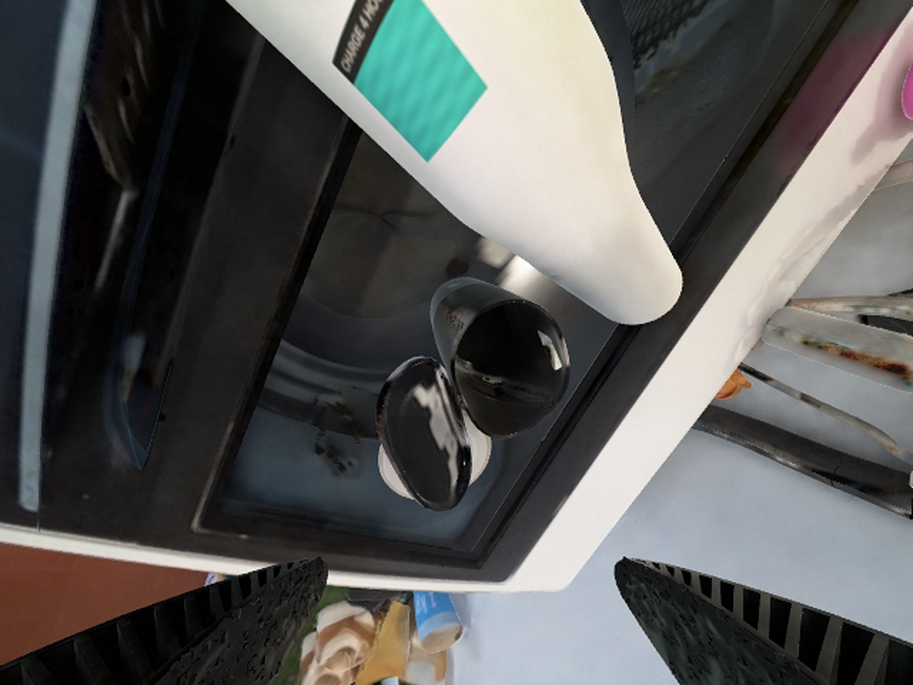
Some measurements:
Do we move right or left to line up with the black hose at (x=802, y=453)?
Right.
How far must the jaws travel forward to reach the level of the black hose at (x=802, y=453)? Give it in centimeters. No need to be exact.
21 cm.
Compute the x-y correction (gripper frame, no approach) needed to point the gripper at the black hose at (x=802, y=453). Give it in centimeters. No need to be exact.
Right by 36 cm; down by 8 cm.
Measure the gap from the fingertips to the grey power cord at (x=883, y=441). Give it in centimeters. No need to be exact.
37 cm.
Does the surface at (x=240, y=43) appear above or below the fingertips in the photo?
Above.
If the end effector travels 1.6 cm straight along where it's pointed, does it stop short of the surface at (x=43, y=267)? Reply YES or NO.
YES.
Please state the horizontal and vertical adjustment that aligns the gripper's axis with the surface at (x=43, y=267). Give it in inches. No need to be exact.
Left by 7 in; up by 3 in.
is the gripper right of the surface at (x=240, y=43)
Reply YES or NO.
YES.
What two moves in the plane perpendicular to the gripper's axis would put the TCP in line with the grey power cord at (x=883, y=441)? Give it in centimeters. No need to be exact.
Right by 34 cm; down by 4 cm.
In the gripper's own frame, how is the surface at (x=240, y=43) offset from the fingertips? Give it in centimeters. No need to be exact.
Left by 10 cm; up by 19 cm; forward by 5 cm.
